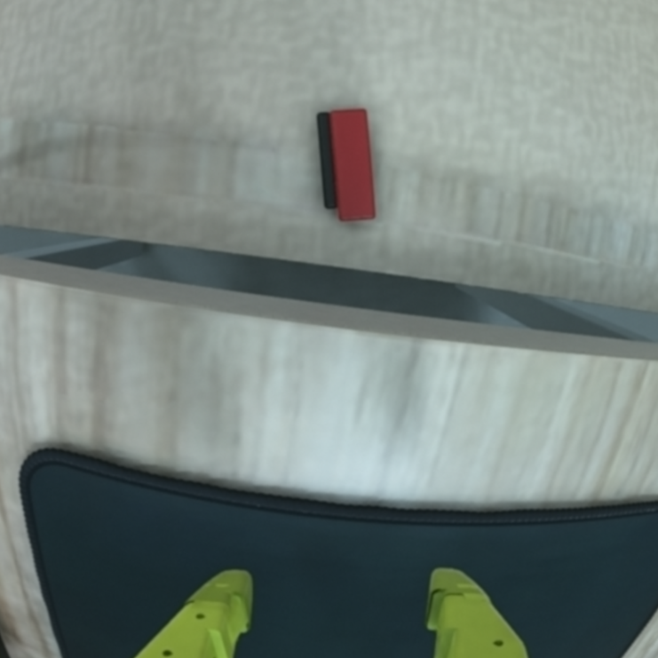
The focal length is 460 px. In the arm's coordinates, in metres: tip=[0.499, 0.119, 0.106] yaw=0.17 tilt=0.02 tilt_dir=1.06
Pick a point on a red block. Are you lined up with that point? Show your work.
Red block: pixel (352, 195)
Going straight down, the gripper lands at: (315, 507)
Offset right in the image ≈ 0.012 m
Offset up in the image ≈ 0.075 m
Image right, in the arm's axes = (cos(yaw), sin(yaw)) = (cos(0.17), sin(0.17)) = (0.986, 0.169)
Image up, in the arm's axes = (-sin(yaw), cos(yaw)) = (-0.169, 0.986)
Move = offset right × image right + offset up × image up = 0.012 × (0.986, 0.169) + 0.075 × (-0.169, 0.986) = (-0.001, 0.076) m
New position = tip + move = (0.499, 0.119) + (-0.001, 0.076) = (0.498, 0.195) m
Length of the move = √((-0.001)² + 0.076²) = 0.076 m
Lined up (within 0.02 m)? 0.076 ≥ 0.02, so no
